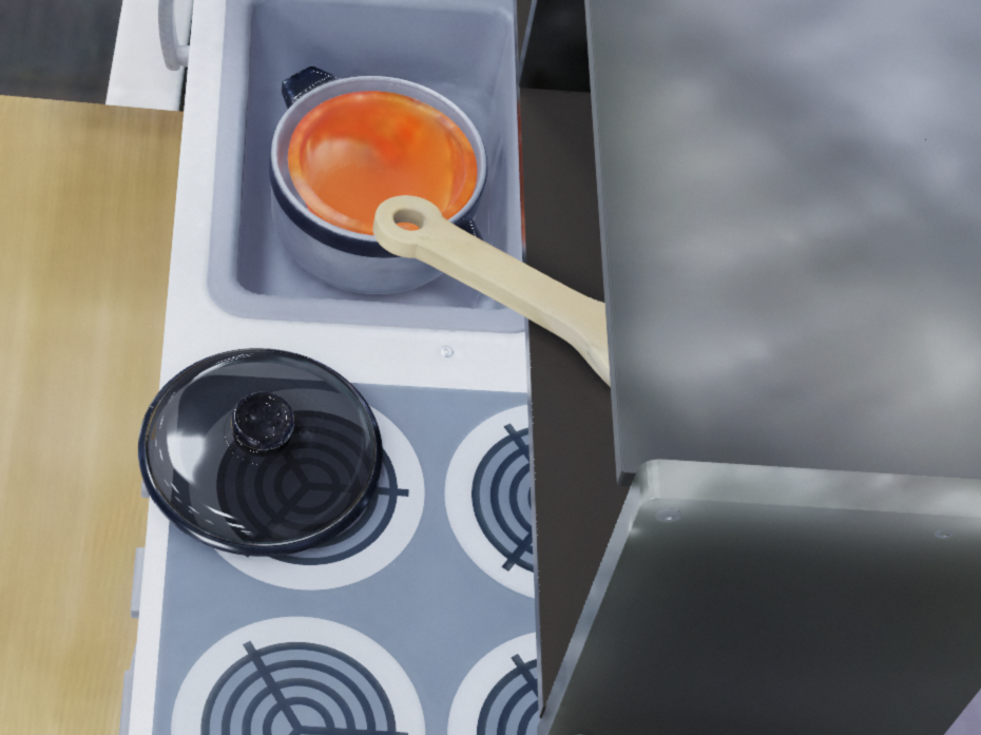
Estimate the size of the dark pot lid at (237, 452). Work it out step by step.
True size ≈ 12.2 cm
Edges: (138, 452), (382, 452)
Size in pixels = 382 − 138 = 244 px
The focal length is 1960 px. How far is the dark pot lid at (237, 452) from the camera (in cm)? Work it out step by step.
Distance = focal length × true size ÷ size in pixels = 1960 × 12.2 ÷ 244 = 98.0 cm
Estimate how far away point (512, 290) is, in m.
0.781
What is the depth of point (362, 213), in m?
1.167
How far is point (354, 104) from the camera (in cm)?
115.6
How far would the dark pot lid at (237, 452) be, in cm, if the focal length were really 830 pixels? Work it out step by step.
Distance = focal length × true size ÷ size in pixels = 830 × 12.2 ÷ 244 = 41.5 cm
